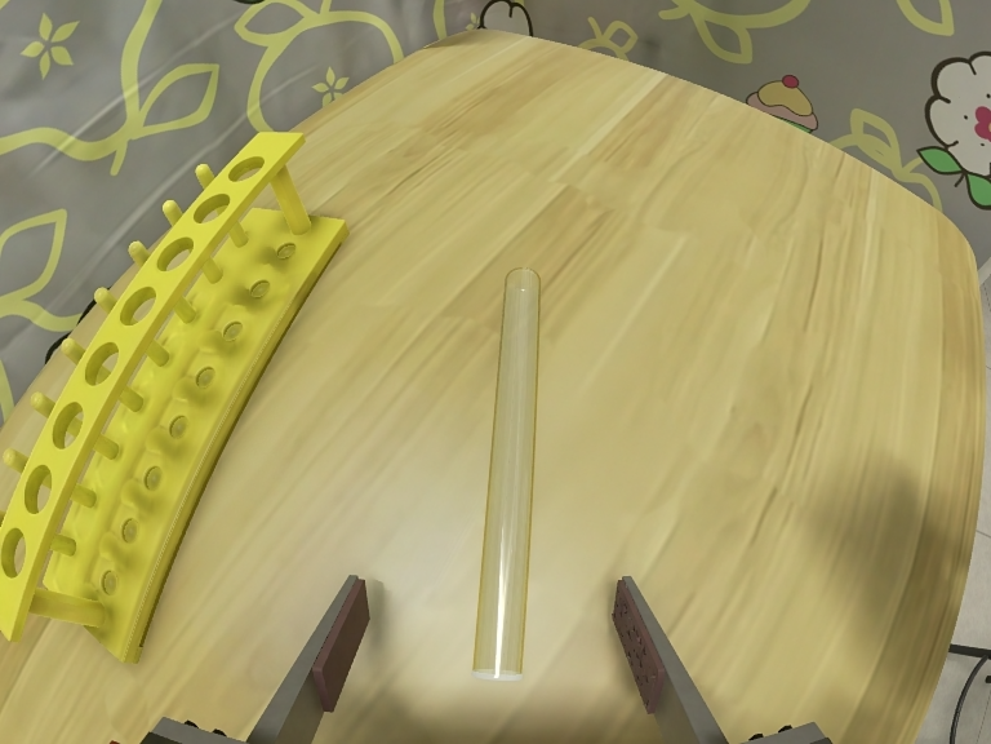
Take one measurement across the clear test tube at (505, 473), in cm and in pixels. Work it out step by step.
Physical span ≈ 1.9 cm
Endpoints: (489, 472), (533, 475)
Apparent span = √((533 - 489)² + (475 - 472)²) = 44 px
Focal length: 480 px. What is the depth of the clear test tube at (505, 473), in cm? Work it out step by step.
Depth = focal length × physical span / apparent span = 480 × 1.9 / 44 = 20.7 cm
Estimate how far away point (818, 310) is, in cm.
25.3
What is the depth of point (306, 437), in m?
0.228
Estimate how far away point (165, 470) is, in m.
0.207
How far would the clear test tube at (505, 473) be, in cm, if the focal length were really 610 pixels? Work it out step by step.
Depth = focal length × physical span / apparent span = 610 × 1.9 / 44 = 26.3 cm
